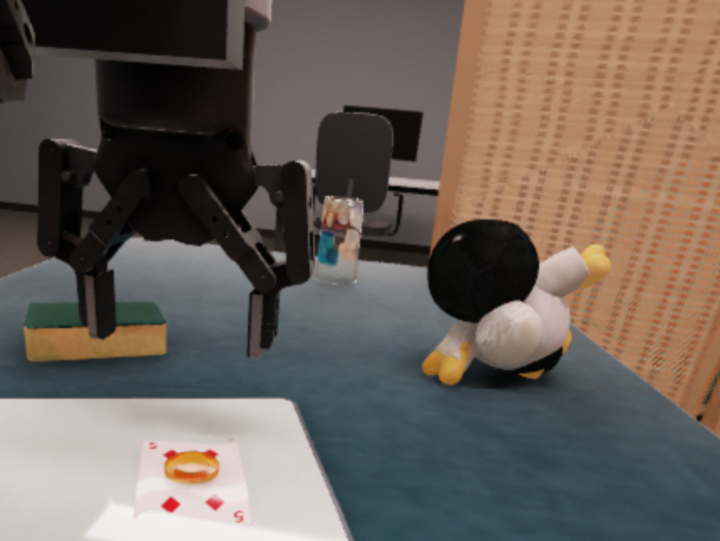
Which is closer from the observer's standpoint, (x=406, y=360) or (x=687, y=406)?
(x=406, y=360)

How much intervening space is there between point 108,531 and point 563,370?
449 millimetres

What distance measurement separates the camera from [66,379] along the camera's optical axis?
396mm

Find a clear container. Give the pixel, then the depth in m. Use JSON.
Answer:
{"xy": [335, 211], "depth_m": 0.790}

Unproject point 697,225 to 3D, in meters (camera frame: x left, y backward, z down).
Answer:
(-0.511, -0.971, -0.046)

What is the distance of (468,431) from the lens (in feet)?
1.303

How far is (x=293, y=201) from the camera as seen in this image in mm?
289

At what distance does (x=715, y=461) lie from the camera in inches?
15.79

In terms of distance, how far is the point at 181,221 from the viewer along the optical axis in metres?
0.293

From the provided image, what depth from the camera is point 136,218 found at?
0.294 meters

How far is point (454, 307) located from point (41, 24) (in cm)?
34.4

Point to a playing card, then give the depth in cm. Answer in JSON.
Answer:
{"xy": [225, 503], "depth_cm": 26.2}

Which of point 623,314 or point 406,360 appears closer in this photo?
point 406,360

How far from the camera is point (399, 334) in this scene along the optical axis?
613 millimetres

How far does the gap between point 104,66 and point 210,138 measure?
53mm

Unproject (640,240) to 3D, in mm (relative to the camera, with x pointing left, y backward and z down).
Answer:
(-438, -988, -25)

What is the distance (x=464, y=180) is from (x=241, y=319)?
548mm

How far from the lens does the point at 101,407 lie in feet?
1.140
